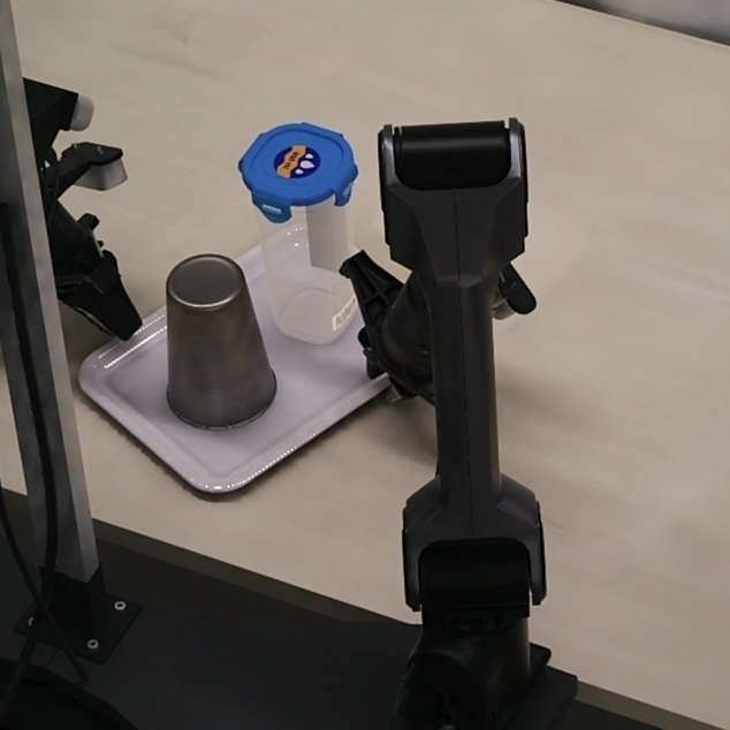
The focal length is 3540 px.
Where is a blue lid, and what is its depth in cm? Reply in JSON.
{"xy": [317, 156], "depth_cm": 272.7}
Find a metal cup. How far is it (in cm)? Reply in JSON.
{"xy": [200, 313], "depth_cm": 269.4}
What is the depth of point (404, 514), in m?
2.416
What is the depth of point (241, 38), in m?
3.091
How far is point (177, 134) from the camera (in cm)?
301.3
